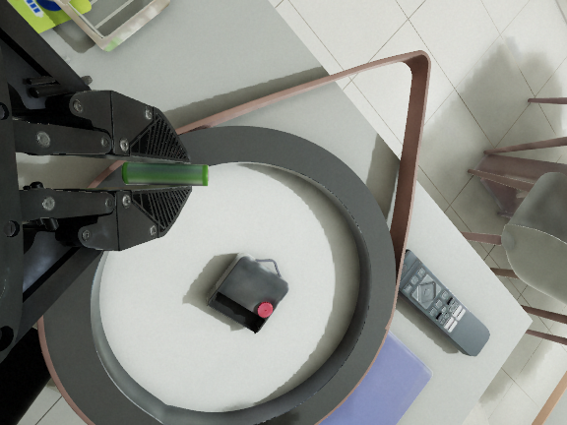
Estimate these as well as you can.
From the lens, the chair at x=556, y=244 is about 984 mm away.
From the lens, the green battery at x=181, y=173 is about 189 mm away.
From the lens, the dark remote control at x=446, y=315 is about 355 mm away.
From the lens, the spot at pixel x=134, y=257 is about 261 mm away.
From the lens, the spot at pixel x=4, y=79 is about 65 mm away.
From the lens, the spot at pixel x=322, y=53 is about 1348 mm away.
